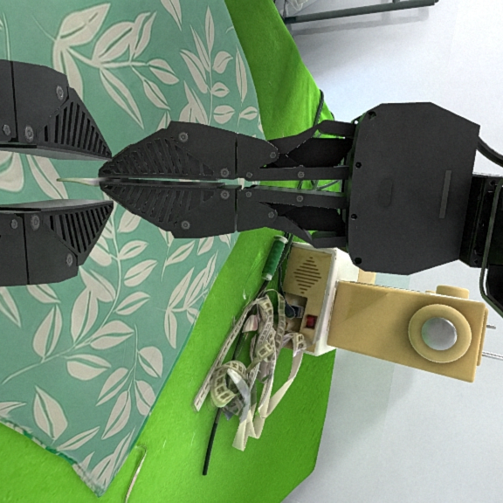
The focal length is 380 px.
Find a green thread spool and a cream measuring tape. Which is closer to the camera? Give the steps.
Green thread spool: at (272, 260), depth ≈ 54.7 cm
Cream measuring tape: at (242, 377), depth ≈ 48.0 cm
Depths: 48.0 < 54.7
Answer: cream measuring tape
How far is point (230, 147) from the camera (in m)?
0.197
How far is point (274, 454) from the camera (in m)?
0.713
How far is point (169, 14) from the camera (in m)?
0.316
